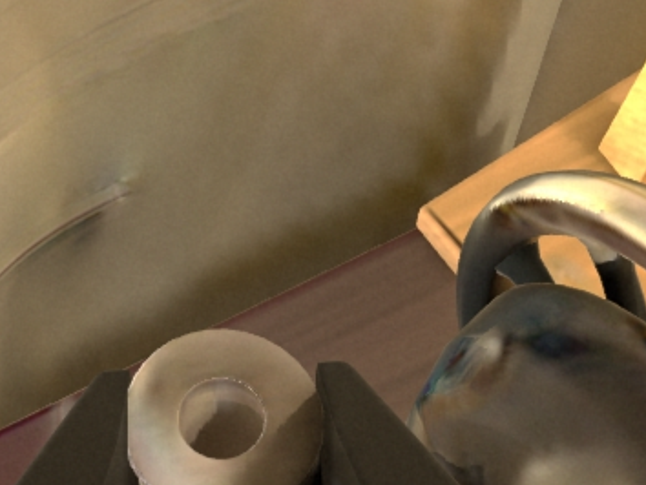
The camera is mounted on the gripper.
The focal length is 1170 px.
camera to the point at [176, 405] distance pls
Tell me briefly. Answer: 0.106 m from the camera.
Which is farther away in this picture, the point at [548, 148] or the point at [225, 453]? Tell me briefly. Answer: The point at [548, 148].
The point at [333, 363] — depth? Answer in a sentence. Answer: I'd say 0.111 m.
